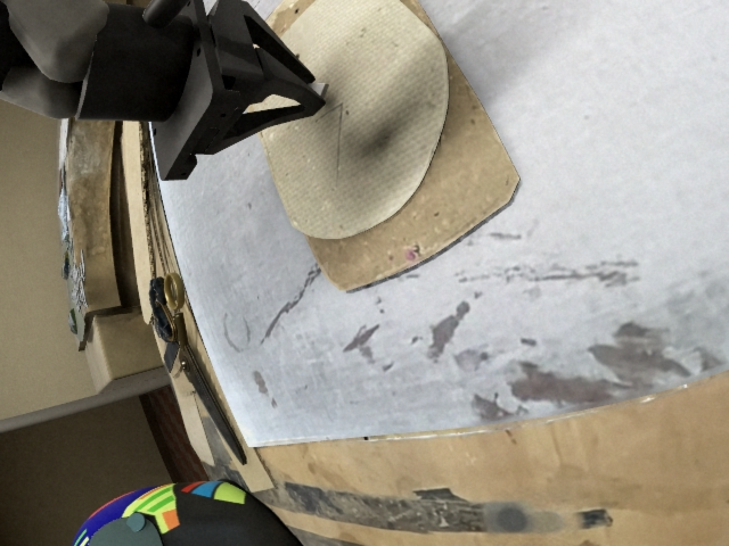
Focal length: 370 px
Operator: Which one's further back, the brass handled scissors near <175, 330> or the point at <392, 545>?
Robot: the brass handled scissors near <175, 330>
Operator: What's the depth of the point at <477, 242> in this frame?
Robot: 18.7 centimeters
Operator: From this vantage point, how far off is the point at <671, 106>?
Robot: 11.4 centimeters
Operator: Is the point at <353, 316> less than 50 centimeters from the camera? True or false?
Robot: true
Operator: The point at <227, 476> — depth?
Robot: 45.9 centimeters
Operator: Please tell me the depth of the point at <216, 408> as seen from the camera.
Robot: 39.1 centimeters
